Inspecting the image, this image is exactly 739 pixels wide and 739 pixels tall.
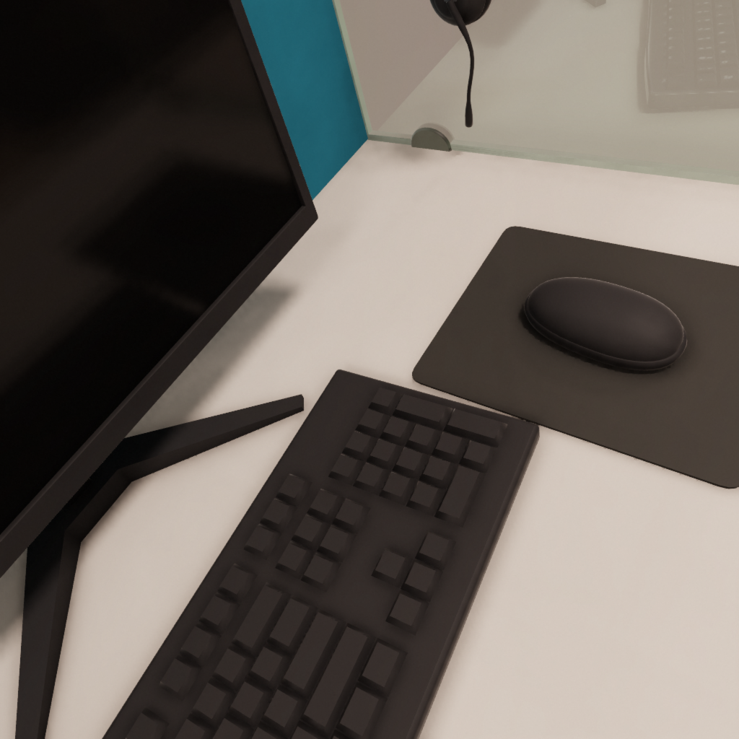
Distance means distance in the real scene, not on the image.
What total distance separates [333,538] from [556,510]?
0.134m

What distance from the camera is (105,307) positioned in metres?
0.336

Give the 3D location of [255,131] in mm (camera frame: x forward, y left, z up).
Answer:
(389, 73, 151)

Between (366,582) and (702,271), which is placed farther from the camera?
(702,271)

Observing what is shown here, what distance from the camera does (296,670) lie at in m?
0.323

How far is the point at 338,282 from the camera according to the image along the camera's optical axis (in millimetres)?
540

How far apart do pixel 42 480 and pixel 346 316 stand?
26.0cm

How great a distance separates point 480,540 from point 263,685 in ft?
0.463

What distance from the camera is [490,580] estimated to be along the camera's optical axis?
350 millimetres

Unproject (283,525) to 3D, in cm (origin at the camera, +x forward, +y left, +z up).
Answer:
(38.2, 5.3, -9.7)

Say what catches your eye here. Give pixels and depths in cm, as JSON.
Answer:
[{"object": "headphones", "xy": [462, 15], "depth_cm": 48.8}, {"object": "computer mouse", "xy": [611, 339], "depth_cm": 40.2}]

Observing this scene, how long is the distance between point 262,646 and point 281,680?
0.074ft

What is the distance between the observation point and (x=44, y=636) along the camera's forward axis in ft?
1.244

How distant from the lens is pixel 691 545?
0.336 metres

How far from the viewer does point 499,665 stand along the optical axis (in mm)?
322

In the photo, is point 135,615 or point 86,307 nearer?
point 86,307

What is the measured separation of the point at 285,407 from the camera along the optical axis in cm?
45.6

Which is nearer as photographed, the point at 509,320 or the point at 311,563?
the point at 311,563
